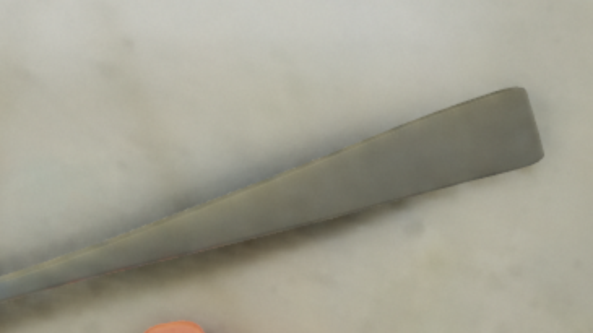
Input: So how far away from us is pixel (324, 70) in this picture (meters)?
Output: About 0.169 m
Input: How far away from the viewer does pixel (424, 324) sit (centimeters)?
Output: About 17.7 cm
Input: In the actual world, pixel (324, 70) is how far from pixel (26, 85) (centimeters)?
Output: About 6.7 cm
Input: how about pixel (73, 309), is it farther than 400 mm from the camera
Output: No
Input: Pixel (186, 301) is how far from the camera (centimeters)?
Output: About 17.4 cm
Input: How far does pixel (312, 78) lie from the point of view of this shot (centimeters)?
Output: About 16.9 cm
